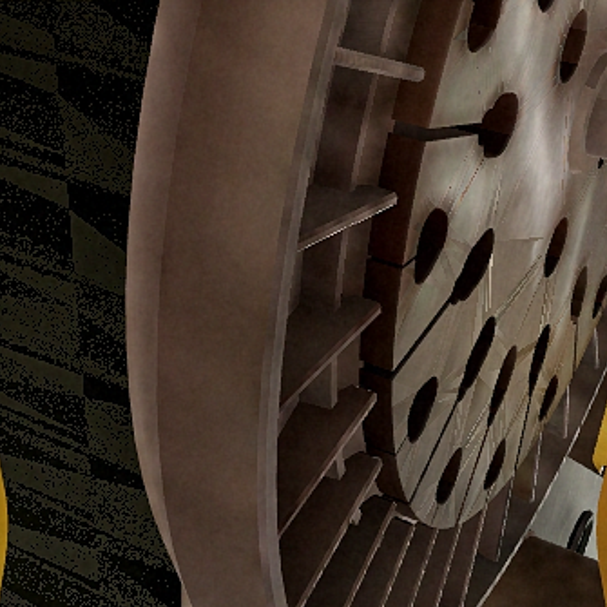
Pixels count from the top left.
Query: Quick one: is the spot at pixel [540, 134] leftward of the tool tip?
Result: No
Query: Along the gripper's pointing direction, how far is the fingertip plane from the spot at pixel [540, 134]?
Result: 8.3 centimeters
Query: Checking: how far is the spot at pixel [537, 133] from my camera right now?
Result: 16.2 centimeters
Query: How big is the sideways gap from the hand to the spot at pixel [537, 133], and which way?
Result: 3.2 centimeters right
